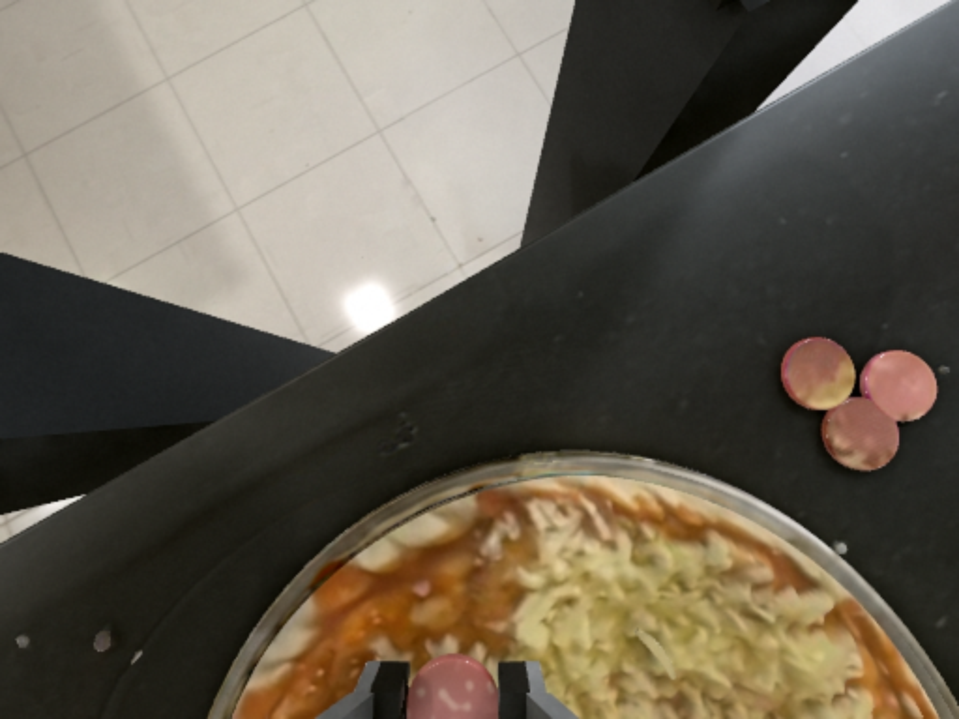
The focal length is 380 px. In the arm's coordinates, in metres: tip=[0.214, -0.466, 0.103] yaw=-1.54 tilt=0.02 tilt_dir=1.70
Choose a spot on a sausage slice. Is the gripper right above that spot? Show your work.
Sausage slice: pixel (830, 377)
Spot straight below the gripper: (459, 631)
Error right in the picture ≈ 0.178 m
Error up in the picture ≈ 0.109 m
Picture right, in the arm's axes = (cos(yaw), sin(yaw)) = (cos(-1.54), sin(-1.54)) = (0.031, -1.000)
Picture up, in the arm's axes = (-sin(yaw), cos(yaw)) = (1.000, 0.031)
Move = error right · picture right + error up · picture up = 0.178 · (0.031, -1.000) + 0.109 · (1.000, 0.031) = (0.115, -0.175) m
Target = tip + move = (0.214, -0.466) + (0.115, -0.175) = (0.329, -0.641) m
Distance to move = √(0.115² + (-0.175)²) = 0.209 m
Lined up (within 0.02 m)? 0.209 ≥ 0.02, so no
